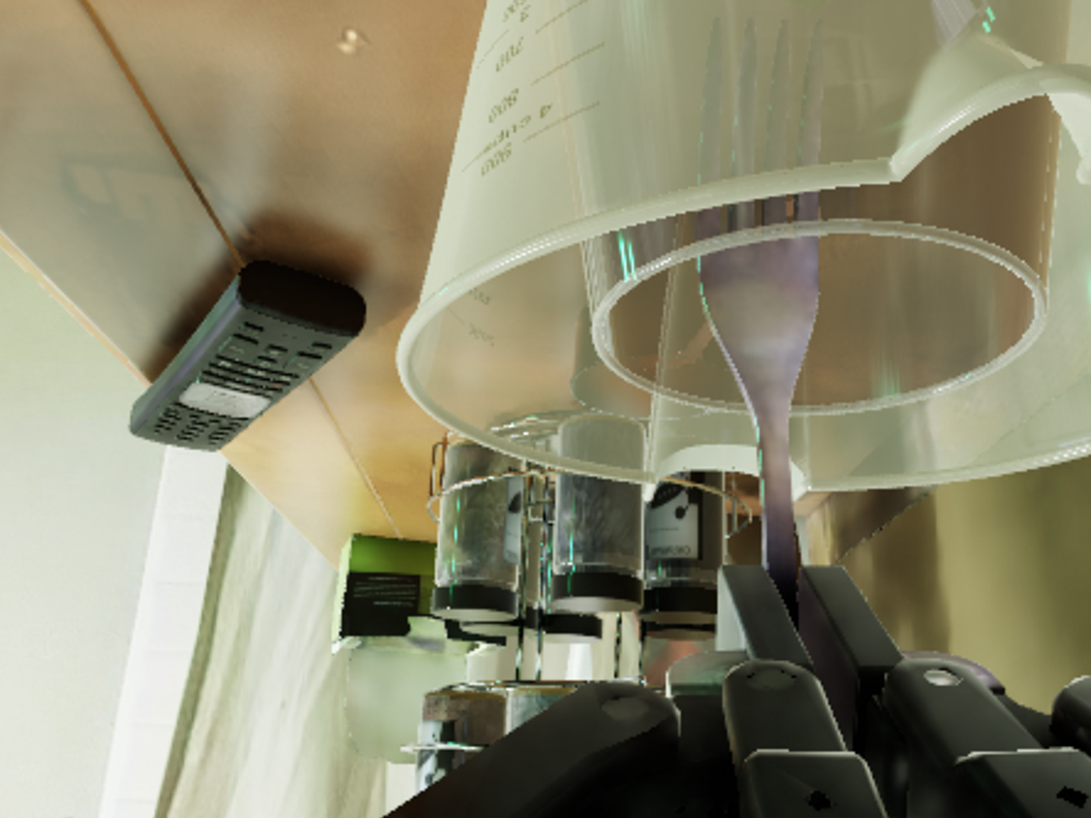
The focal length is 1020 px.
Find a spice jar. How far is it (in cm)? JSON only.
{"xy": [613, 544], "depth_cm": 47.5}
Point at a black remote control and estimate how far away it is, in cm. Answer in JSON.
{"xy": [278, 303], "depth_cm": 38.3}
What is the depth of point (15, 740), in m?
1.60
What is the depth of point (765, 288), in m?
0.18
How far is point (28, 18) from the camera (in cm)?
26.8
